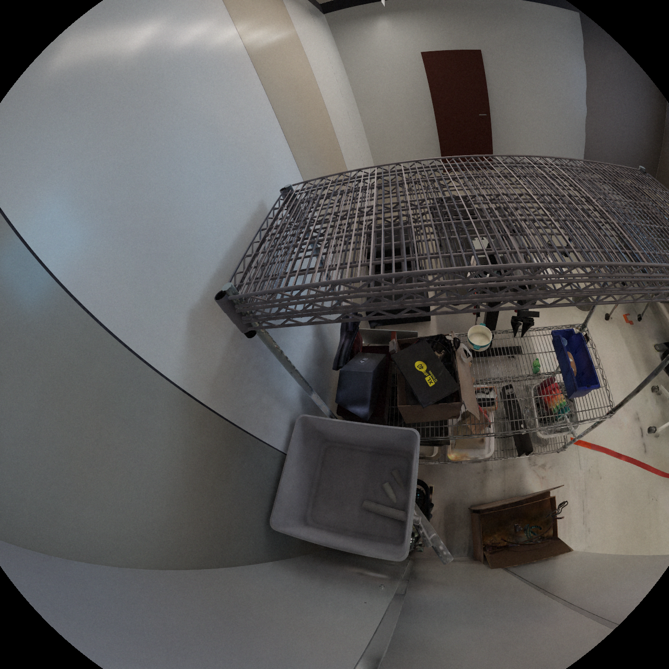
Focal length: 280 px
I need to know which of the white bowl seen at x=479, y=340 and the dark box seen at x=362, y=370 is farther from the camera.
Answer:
white bowl
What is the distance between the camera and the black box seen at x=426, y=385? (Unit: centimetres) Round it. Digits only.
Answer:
97
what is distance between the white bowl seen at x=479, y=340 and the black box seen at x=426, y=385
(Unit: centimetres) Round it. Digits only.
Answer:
52
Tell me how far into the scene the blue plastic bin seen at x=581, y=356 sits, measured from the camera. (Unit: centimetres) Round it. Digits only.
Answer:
95
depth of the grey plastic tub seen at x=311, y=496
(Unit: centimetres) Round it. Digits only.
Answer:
94
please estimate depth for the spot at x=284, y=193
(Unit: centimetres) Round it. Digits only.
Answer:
83
